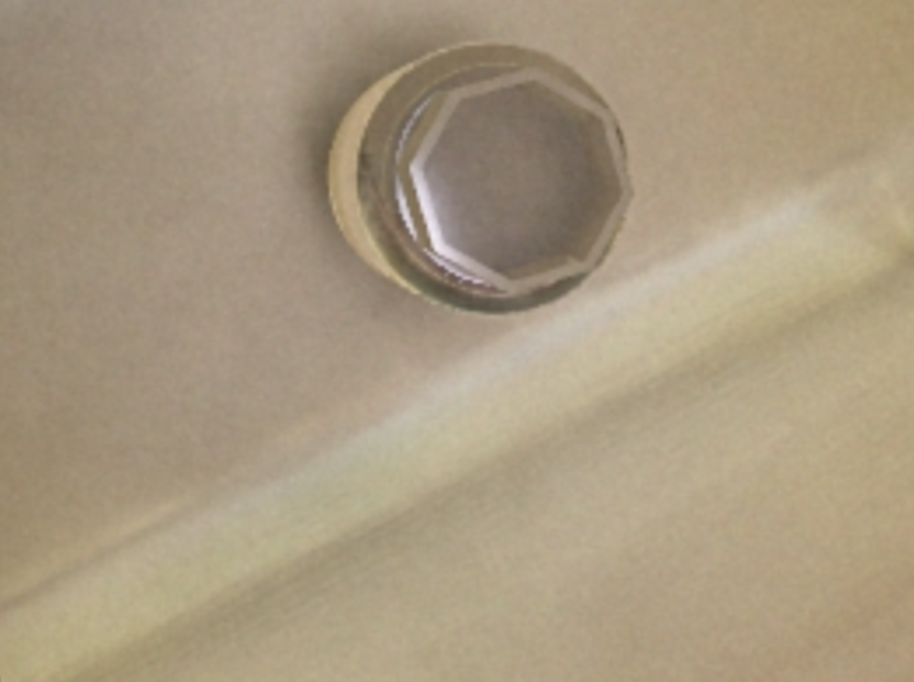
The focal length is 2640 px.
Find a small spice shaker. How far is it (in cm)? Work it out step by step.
Position in the image: (502, 229)
Opposite edges: (385, 276), (584, 77)
Apparent size = √((584 − 385)² + (276 − 77)²) = 281 px
True size ≈ 4.0 cm
Depth = focal length × true size / apparent size = 2640 × 4.0 / 281 = 37.6 cm
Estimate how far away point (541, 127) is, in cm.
35.0
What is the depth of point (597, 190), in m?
0.352
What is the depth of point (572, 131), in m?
0.351
